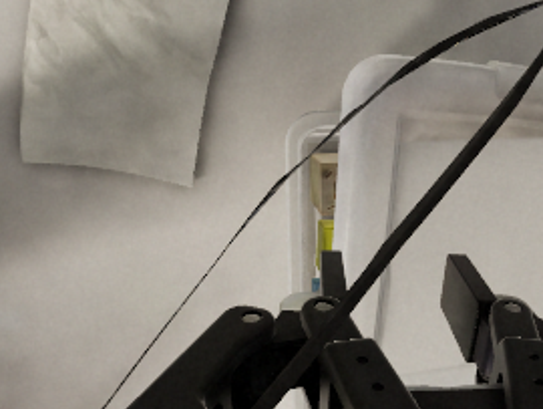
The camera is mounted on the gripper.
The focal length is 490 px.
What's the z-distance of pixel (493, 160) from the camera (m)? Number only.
0.227

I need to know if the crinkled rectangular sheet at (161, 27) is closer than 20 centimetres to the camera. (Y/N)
N

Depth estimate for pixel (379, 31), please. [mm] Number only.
323

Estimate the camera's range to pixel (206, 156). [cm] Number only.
33.4

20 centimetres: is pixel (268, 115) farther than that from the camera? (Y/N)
Y

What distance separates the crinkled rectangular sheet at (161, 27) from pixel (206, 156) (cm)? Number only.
9.3

